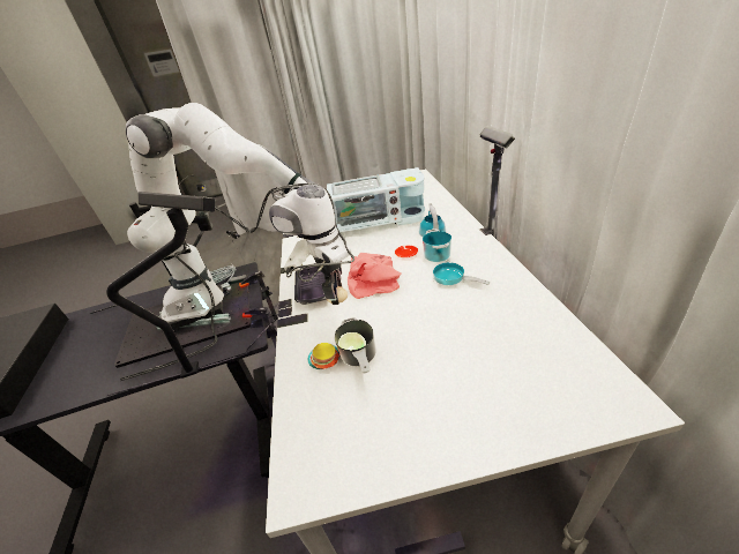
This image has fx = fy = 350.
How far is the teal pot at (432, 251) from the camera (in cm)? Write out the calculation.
Actual size ≈ 11.0 cm
Edge pixels: (422, 245), (451, 245)
Apparent size = 451 - 422 = 29 px
Depth = focal length × actual size / apparent size = 350 × 11.0 / 29 = 132.8 cm
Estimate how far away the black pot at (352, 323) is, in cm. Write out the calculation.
Actual size ≈ 14.9 cm
Edge pixels: (351, 317), (359, 365)
Apparent size = √((359 - 351)² + (365 - 317)²) = 49 px
Depth = focal length × actual size / apparent size = 350 × 14.9 / 49 = 106.4 cm
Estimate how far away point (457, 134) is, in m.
2.251
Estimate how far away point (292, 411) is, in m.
0.916
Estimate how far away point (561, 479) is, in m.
1.403
